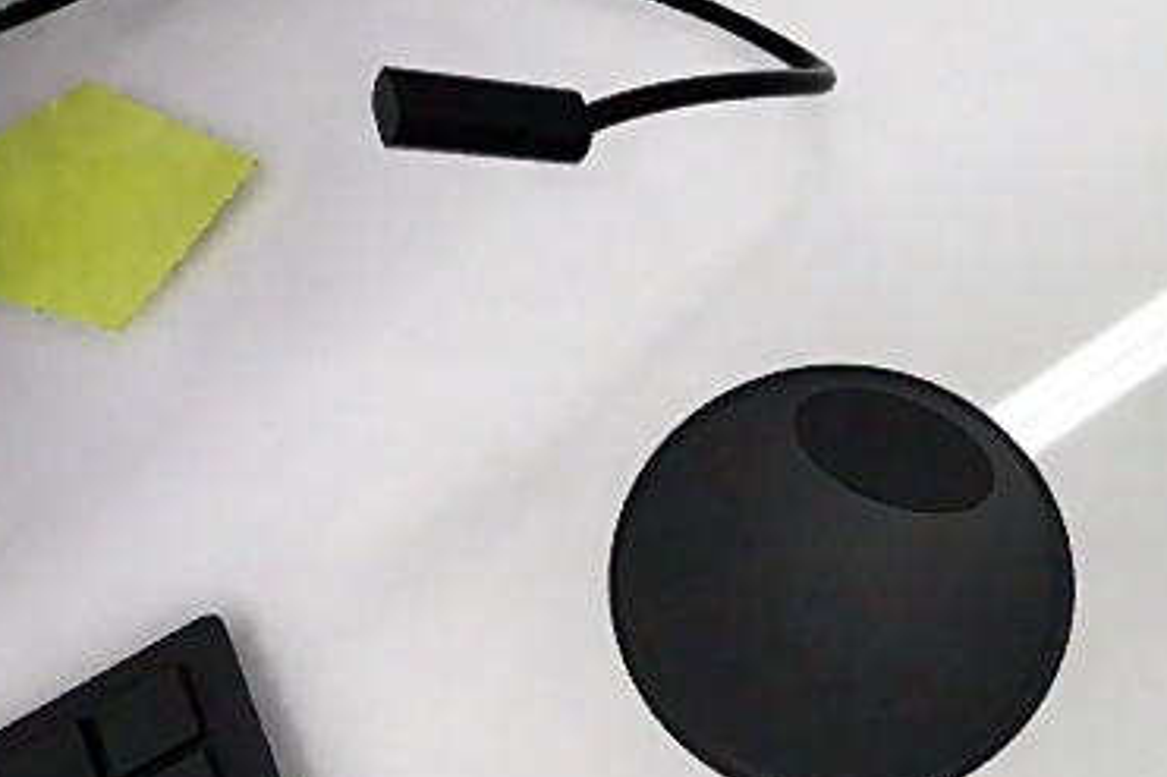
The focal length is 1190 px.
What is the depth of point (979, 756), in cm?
21.9
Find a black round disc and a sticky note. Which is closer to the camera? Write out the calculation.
Black round disc: pixel (838, 640), depth ≈ 23.0 cm
Sticky note: pixel (23, 221), depth ≈ 31.0 cm
Compare the depths: 23.0 < 31.0
Answer: black round disc
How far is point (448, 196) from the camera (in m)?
0.288
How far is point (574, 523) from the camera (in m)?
0.254
